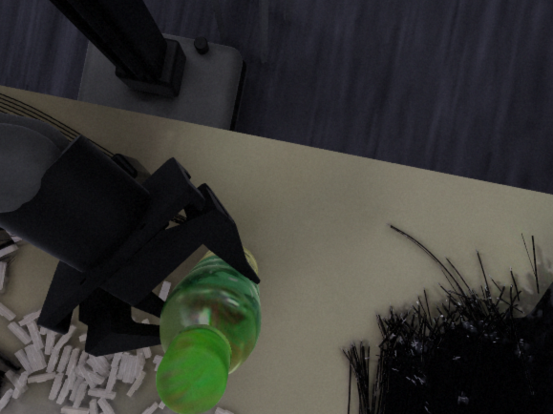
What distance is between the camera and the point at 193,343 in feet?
0.393

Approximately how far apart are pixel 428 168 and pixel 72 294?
118.2 centimetres

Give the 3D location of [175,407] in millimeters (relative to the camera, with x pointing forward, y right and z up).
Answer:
(116, -43, -83)

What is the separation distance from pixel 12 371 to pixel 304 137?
975mm

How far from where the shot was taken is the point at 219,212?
0.502ft

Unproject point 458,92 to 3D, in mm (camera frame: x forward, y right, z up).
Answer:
(1125, 651, 414)

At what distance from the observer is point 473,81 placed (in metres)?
1.129

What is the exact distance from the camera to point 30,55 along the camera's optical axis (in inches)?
41.18

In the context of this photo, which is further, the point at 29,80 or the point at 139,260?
the point at 29,80

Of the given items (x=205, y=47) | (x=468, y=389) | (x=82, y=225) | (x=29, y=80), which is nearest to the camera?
(x=82, y=225)

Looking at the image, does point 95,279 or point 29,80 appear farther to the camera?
point 29,80

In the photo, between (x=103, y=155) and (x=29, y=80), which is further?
(x=29, y=80)

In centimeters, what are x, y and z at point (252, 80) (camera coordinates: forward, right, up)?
(108.7, -9.7, 45.8)

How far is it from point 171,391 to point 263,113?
1.055m

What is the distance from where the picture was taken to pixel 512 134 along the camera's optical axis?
1132 mm

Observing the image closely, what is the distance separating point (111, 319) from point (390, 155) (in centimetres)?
109.9

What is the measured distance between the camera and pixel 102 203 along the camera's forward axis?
0.442 ft

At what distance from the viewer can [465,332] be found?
327mm

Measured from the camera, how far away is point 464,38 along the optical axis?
113.2 cm

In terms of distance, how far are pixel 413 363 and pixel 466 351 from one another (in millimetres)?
55

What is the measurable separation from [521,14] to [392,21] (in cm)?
46.6

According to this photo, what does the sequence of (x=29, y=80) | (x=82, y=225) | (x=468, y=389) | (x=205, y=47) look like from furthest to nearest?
(x=29, y=80) > (x=205, y=47) > (x=468, y=389) > (x=82, y=225)

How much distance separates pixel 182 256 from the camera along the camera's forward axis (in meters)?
0.153
